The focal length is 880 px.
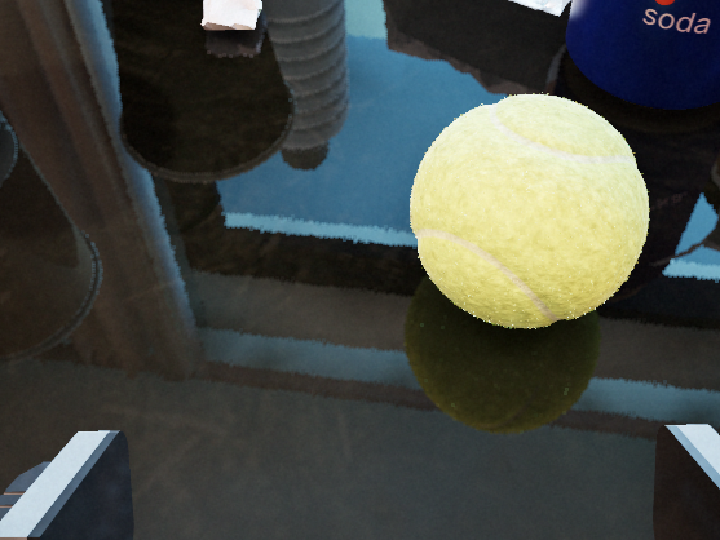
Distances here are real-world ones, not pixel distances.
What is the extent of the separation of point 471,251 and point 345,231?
68 mm

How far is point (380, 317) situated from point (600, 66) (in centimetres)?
11.7

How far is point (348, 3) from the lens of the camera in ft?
1.129

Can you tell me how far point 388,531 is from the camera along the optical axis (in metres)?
0.219

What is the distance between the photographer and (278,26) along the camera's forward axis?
0.336 meters

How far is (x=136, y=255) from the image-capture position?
27.2 centimetres

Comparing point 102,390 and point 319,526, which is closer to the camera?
point 319,526

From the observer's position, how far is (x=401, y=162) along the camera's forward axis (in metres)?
0.293

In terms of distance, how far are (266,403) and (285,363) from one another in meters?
0.013

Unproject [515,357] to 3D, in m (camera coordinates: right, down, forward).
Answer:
(0.043, 0.024, 0.248)

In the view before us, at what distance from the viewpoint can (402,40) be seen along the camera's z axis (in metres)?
0.330

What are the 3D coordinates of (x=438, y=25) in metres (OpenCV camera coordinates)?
(0.030, -0.093, 0.335)

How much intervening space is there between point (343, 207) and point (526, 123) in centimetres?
8.3

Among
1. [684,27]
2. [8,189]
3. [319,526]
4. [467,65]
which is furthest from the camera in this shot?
[467,65]

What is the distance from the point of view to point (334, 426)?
0.774 ft

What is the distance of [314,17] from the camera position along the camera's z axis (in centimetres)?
33.9

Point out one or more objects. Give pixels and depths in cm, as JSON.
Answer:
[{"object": "tennis ball", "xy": [515, 247], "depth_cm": 21.0}]

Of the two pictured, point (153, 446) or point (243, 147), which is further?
point (243, 147)
